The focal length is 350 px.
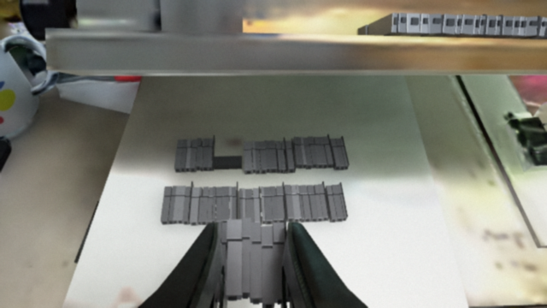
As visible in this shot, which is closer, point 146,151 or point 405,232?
point 405,232

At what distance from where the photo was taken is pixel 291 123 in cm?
25.5

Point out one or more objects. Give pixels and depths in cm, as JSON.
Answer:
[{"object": "grey rectangular block", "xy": [409, 21], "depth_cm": 10.3}, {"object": "white papers", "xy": [114, 92], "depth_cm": 40.4}]

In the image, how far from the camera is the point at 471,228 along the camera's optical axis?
0.716 feet

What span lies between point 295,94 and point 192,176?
4.07 inches

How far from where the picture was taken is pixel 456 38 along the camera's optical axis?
10.7 centimetres

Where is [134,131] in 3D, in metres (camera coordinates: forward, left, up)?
(0.243, 0.096, 0.016)

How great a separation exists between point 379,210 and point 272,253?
0.13 meters

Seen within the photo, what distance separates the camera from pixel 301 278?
0.07m

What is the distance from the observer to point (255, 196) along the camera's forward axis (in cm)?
21.2

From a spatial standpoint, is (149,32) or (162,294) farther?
(149,32)

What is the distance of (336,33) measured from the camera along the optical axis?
125 millimetres

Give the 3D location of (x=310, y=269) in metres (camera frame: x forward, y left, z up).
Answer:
(0.077, -0.008, -0.025)

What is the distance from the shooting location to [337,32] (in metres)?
0.12

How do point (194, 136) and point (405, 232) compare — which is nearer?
point (405, 232)

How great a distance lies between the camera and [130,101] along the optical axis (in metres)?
0.40

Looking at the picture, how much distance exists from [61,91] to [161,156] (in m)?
0.25

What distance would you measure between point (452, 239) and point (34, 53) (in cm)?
46.8
